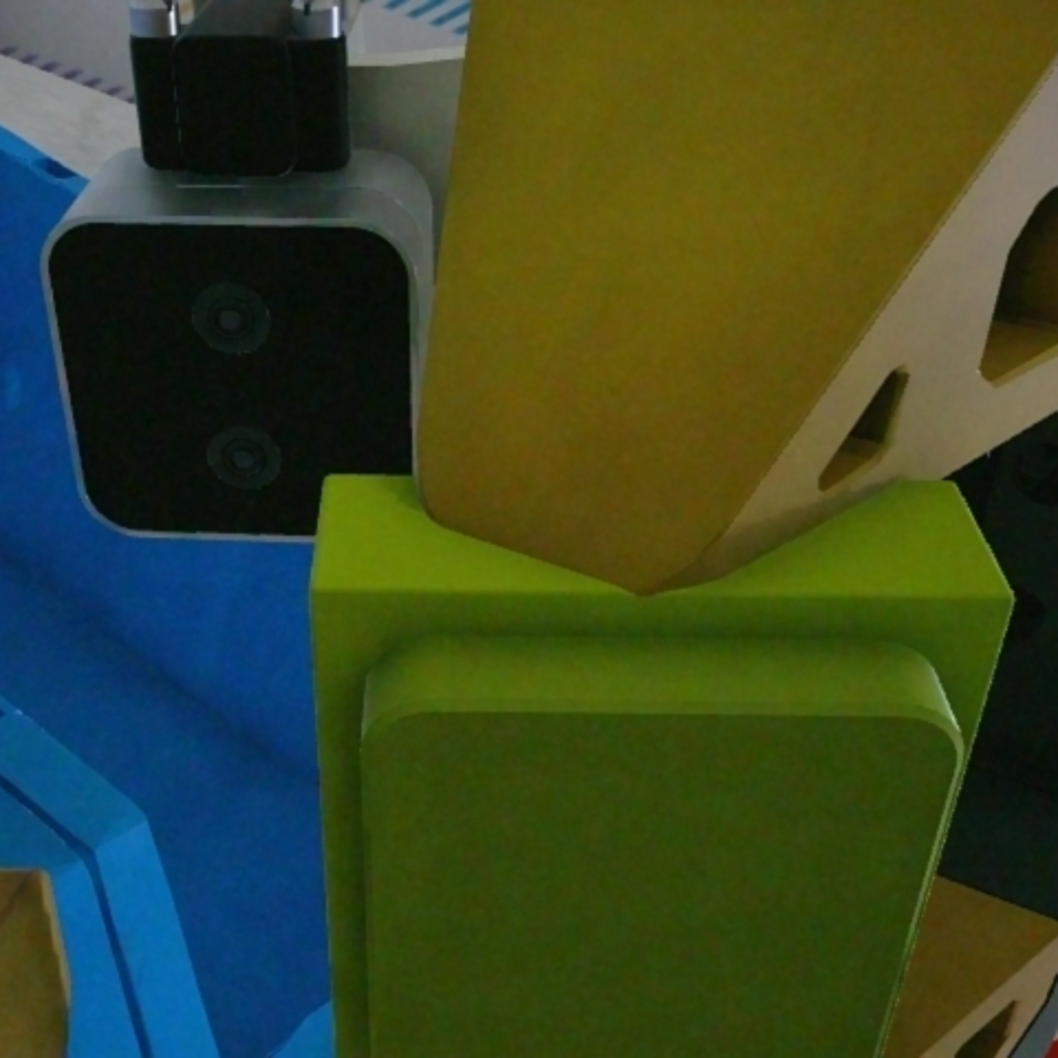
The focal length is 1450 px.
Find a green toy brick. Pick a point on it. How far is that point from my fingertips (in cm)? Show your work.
Where the fingertips would meet: at (572, 931), depth ≈ 9.0 cm
Green toy brick: at (728, 865), depth ≈ 6.8 cm
Ahead = object depth − fingertip depth = 6.8 − 9.0 = -2.2 cm
Right of the fingertips ≈ 0.5 cm
Down from the fingertips ≈ -0.9 cm
Straight-line distance = √(ahead² + right² + down²) = √((-2.2)² + 0.5² + (-0.9)²) = 2.4 cm
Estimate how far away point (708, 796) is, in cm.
6.5
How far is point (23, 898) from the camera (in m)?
0.082
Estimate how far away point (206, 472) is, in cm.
17.3
